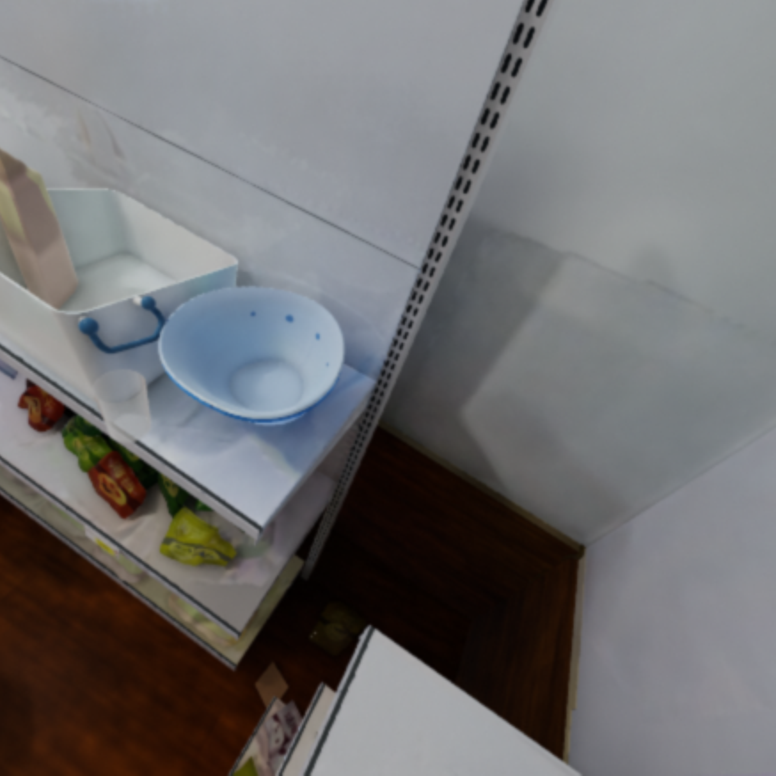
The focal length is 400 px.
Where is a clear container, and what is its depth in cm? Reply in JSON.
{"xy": [116, 388], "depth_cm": 50.6}
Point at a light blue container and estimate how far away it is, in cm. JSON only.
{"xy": [263, 331], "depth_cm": 64.0}
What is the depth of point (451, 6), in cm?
39.4
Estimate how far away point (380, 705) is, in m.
0.422
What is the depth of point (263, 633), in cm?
132.1
